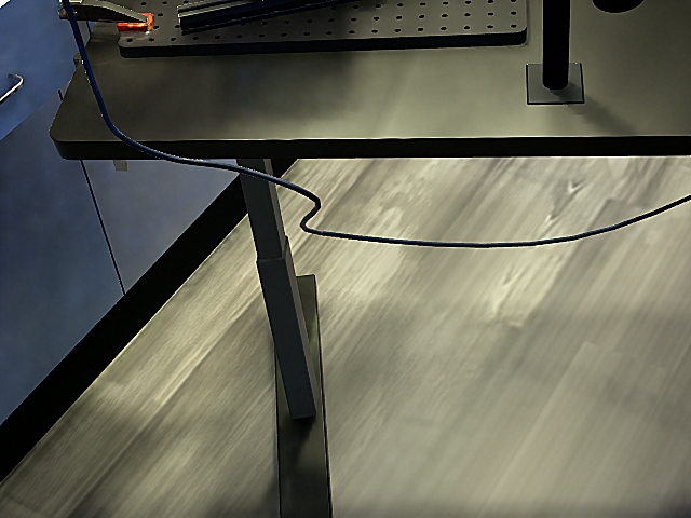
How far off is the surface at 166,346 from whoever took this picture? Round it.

About 2.2 meters from the camera.

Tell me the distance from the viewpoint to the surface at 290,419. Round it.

It's 2.0 meters away.

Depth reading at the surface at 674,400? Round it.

It's about 2.0 meters away.

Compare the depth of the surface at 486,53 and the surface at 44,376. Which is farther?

The surface at 44,376 is more distant.

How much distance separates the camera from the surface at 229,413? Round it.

It's roughly 2.1 meters from the lens.

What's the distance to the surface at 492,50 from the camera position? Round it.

I'd estimate 1.4 meters.

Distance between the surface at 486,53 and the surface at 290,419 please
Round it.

It's about 0.8 meters.

